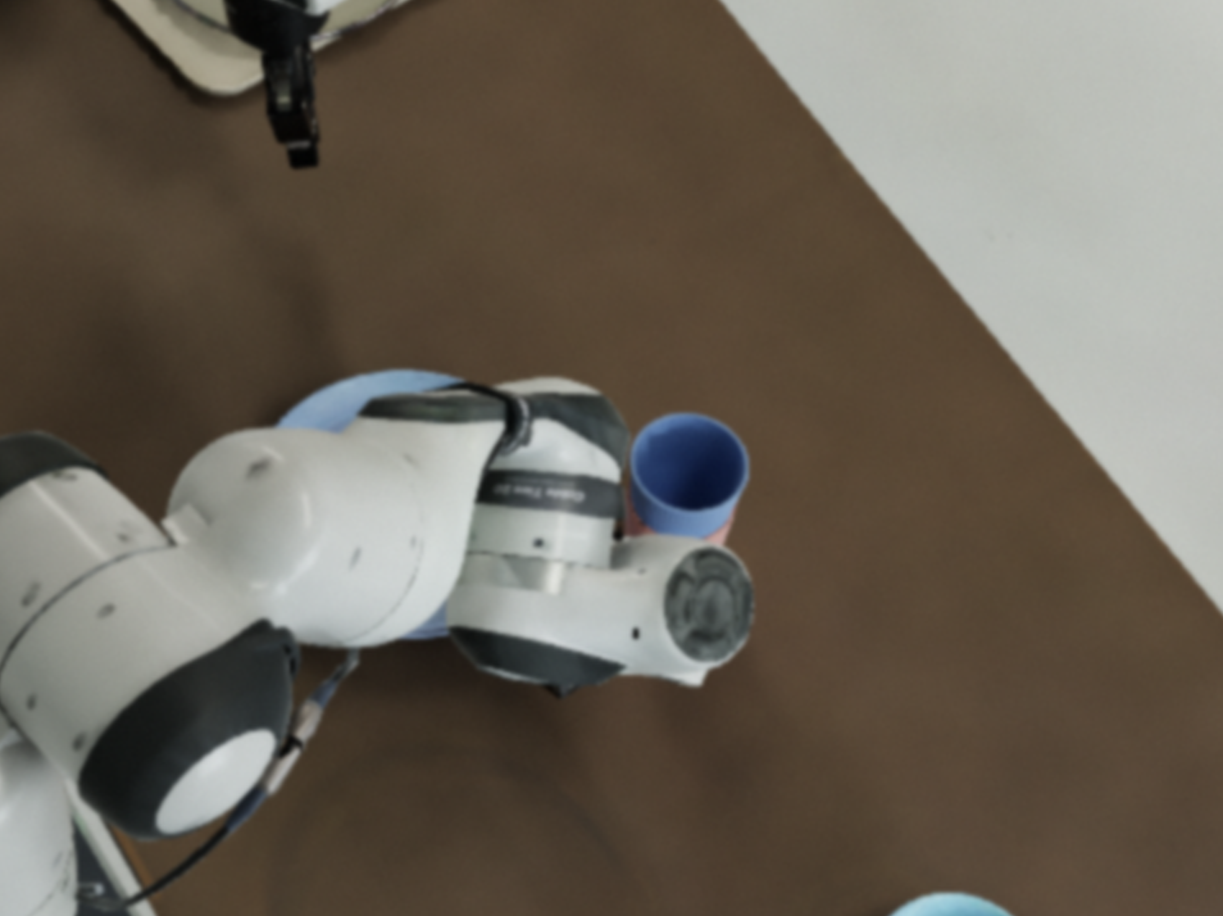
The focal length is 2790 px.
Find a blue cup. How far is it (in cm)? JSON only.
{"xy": [678, 447], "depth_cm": 199.2}
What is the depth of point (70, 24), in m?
2.293
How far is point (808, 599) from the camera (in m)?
2.059
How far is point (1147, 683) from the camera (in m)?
2.056
